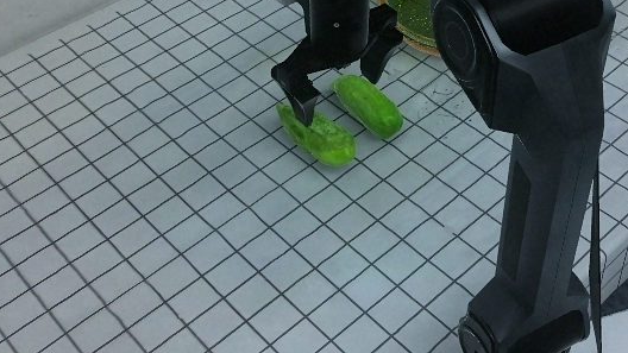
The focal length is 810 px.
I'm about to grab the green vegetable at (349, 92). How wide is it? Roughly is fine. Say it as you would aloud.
five centimetres
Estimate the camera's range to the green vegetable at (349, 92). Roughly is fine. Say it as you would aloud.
one hundred two centimetres
